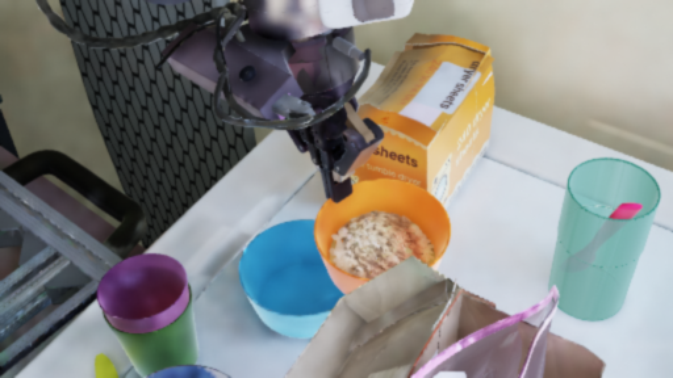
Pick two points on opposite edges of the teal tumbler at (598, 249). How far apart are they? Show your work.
True size ~ 15.6 cm
Endpoints: (581, 320), (621, 159)
Size in pixels = sqrt((621 - 581)**2 + (320 - 159)**2) = 166 px
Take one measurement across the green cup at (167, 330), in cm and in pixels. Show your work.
True size ~ 6.4 cm
Endpoints: (122, 346), (194, 322)
Size in pixels = sqrt((194 - 122)**2 + (346 - 322)**2) = 76 px
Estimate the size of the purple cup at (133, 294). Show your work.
True size ~ 7.6 cm
Endpoints: (98, 302), (187, 284)
Size in pixels = sqrt((187 - 98)**2 + (302 - 284)**2) = 91 px
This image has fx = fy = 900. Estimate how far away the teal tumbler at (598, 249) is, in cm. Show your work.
Depth = focal length * true size / size in pixels = 900 * 15.6 / 166 = 84.6 cm
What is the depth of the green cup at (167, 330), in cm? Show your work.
Depth = focal length * true size / size in pixels = 900 * 6.4 / 76 = 75.8 cm
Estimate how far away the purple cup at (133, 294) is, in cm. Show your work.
Depth = focal length * true size / size in pixels = 900 * 7.6 / 91 = 75.2 cm
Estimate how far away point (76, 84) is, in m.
1.727
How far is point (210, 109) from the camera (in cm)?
139.2
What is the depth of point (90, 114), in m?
1.771
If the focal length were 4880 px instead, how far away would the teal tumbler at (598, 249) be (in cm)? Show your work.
Depth = focal length * true size / size in pixels = 4880 * 15.6 / 166 = 458.6 cm
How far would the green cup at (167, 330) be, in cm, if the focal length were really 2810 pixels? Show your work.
Depth = focal length * true size / size in pixels = 2810 * 6.4 / 76 = 236.6 cm
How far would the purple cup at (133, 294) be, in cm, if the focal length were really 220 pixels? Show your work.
Depth = focal length * true size / size in pixels = 220 * 7.6 / 91 = 18.4 cm
